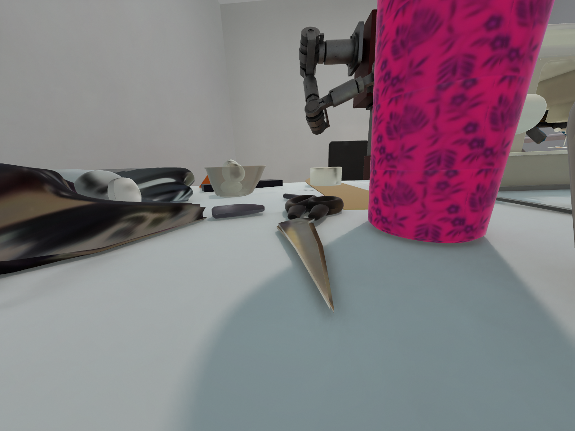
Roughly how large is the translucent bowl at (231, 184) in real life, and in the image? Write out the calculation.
Real span ~ 10.0 cm
Edges: (210, 182), (259, 180)
Span in pixels = sqrt((259 - 210)**2 + (182 - 180)**2) = 49 px
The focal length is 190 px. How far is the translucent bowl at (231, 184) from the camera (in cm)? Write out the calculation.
Depth = focal length * real span / span in pixels = 190 * 10.0 / 49 = 38.8 cm
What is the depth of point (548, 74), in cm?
37.9
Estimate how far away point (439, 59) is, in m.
0.11
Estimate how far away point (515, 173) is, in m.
0.35
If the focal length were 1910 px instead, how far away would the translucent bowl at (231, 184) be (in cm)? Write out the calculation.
Depth = focal length * real span / span in pixels = 1910 * 10.0 / 49 = 389.8 cm
